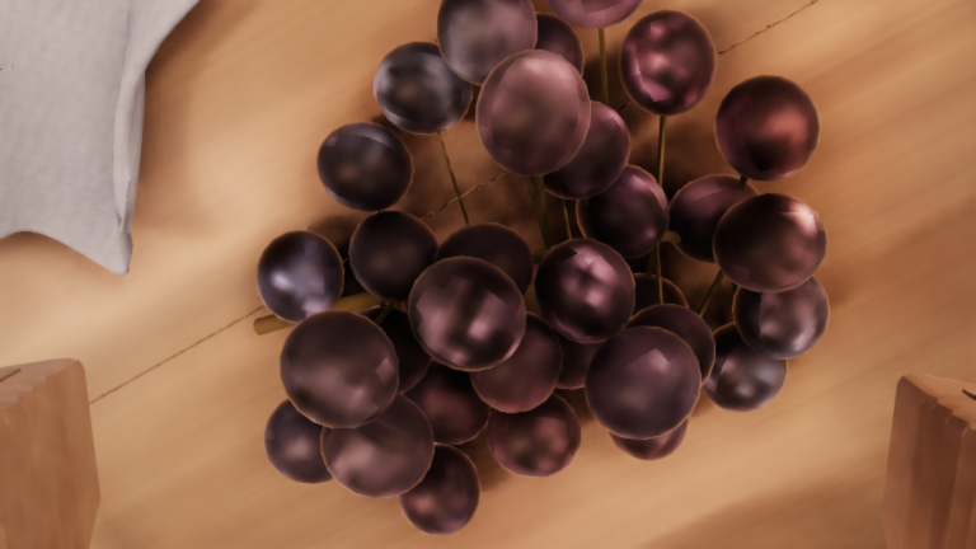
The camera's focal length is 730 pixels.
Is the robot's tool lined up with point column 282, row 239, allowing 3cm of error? No.
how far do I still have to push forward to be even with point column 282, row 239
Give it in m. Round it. 0.05m.
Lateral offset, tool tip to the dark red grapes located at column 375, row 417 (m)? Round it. 0.02m left.
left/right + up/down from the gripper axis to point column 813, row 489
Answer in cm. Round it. 8cm right, 5cm down.
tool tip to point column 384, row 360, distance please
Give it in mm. 23mm.
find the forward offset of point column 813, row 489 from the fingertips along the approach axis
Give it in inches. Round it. 3in.
